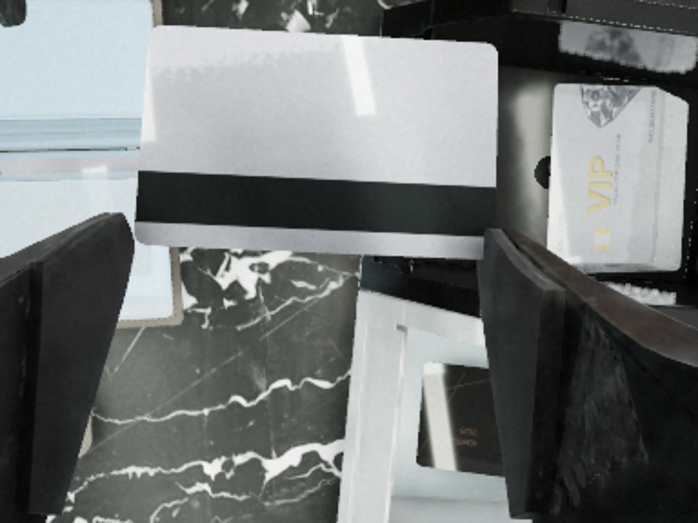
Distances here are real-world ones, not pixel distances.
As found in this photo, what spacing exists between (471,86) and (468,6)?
0.325ft

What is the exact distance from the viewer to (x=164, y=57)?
15.5 centimetres

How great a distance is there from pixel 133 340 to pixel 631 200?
9.88 inches

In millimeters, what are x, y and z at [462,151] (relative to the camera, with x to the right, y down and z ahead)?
(28, -27, 154)

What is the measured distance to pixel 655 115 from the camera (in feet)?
0.994

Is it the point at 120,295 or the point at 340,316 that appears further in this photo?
the point at 340,316

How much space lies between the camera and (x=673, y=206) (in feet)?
1.030

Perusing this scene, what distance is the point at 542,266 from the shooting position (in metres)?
0.120

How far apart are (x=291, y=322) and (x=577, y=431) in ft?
0.715

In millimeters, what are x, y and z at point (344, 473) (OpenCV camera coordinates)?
(-2, 97, 290)

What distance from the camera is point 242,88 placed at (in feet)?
0.507

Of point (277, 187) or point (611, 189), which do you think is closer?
point (277, 187)

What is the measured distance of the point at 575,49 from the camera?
266 mm

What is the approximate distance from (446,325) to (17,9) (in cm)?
21.8

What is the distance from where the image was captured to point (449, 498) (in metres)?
0.325

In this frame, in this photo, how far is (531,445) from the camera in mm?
115

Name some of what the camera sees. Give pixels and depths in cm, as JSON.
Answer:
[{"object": "silver card", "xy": [589, 118], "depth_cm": 30.1}]

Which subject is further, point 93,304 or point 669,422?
point 93,304
